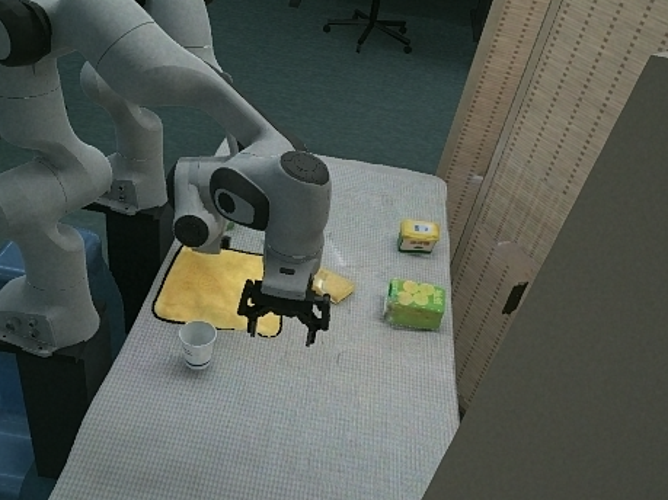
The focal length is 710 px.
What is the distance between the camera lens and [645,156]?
52.0 centimetres

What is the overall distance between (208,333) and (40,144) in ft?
1.628

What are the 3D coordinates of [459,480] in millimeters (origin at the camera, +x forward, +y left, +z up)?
(821, -145, -267)

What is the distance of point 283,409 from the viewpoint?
1.408m

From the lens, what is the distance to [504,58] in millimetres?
2171

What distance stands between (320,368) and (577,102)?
0.927 metres

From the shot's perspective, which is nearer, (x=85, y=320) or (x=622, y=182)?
(x=622, y=182)

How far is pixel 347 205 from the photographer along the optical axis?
79.00 inches

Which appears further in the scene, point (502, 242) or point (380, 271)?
point (502, 242)

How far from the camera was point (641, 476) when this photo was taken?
31.16 inches

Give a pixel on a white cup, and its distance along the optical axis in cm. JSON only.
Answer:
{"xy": [197, 352], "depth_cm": 141.2}

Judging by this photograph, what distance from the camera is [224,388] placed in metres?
1.428

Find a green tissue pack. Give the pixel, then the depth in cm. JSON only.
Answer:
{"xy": [399, 298], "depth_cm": 162.0}

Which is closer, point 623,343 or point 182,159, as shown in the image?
point 623,343

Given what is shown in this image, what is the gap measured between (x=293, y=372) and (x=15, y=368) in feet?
2.310

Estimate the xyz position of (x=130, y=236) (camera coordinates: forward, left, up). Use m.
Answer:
(1.880, 0.532, 0.036)

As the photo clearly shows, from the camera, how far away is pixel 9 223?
3.901ft

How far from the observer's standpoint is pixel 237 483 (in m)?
1.264

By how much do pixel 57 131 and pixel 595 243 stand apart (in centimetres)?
93.1
